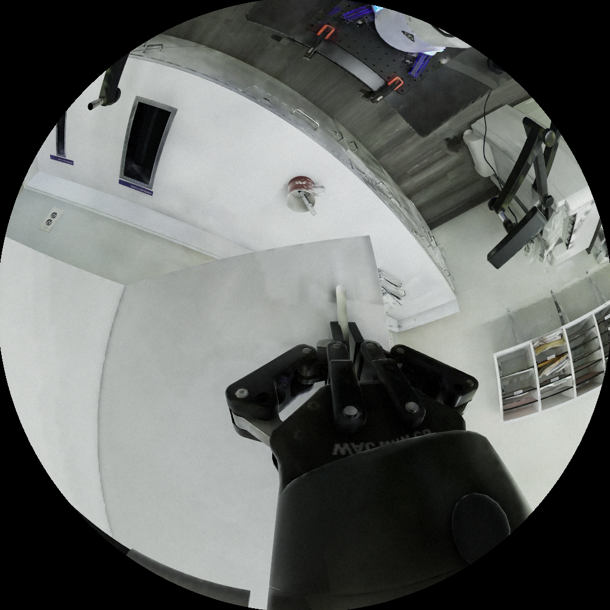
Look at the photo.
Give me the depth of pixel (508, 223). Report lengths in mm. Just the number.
279
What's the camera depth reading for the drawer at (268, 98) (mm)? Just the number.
446
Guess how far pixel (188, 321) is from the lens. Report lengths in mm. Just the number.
232
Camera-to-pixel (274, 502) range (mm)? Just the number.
128
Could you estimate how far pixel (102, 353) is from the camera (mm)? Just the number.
248
